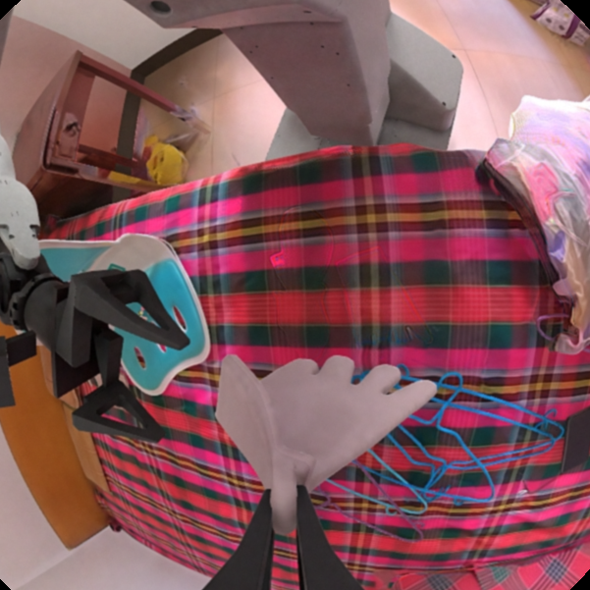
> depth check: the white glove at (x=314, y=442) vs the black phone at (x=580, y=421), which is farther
black phone
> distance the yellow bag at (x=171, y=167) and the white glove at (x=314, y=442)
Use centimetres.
126.1
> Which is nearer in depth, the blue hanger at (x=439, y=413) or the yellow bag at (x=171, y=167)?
blue hanger
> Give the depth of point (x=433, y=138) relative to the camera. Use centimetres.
60.7
